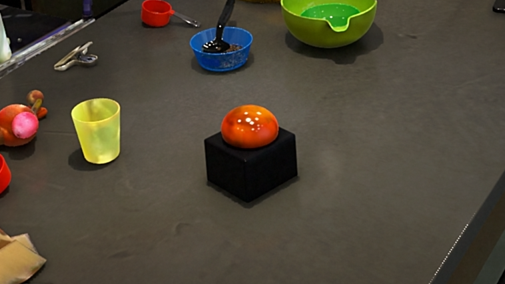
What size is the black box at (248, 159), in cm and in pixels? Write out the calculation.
True size: about 12.9 cm
Edges: (222, 189), (278, 126)
Size in the image = sqrt((278 - 222)^2 + (189 - 126)^2) = 84 px
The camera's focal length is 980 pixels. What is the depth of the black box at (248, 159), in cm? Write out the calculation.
Distance = focal length * true size / size in the image = 980 * 12.9 / 84 = 150.5 cm
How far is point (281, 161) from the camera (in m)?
1.47
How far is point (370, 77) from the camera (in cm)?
177.7
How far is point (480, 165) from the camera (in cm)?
149.1
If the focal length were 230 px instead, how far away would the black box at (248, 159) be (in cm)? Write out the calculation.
Distance = focal length * true size / size in the image = 230 * 12.9 / 84 = 35.3 cm
